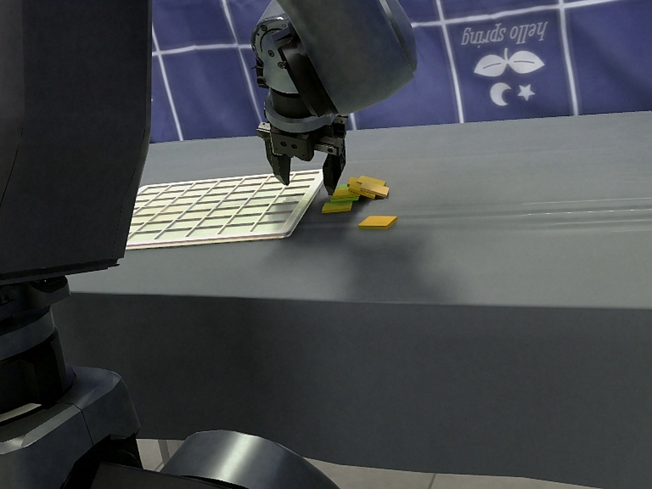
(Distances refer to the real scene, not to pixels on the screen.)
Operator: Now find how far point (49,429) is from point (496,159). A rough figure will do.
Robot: roughly 0.58 metres
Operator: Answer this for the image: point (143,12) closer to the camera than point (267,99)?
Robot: yep
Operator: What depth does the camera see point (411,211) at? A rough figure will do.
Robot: Its depth is about 0.67 metres.
